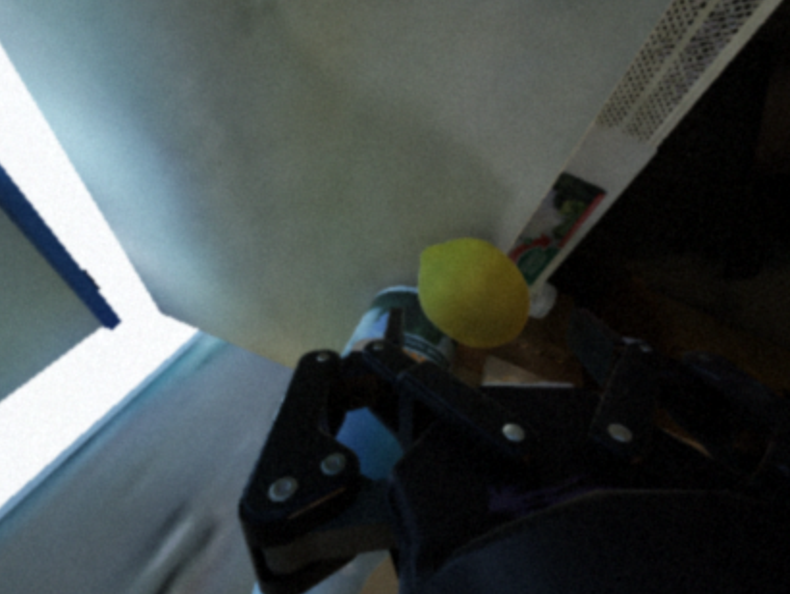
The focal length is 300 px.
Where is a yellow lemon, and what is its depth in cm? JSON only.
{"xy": [494, 313], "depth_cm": 16.9}
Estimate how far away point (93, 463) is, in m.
0.321
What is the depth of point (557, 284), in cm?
117.7
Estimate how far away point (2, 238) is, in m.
0.267
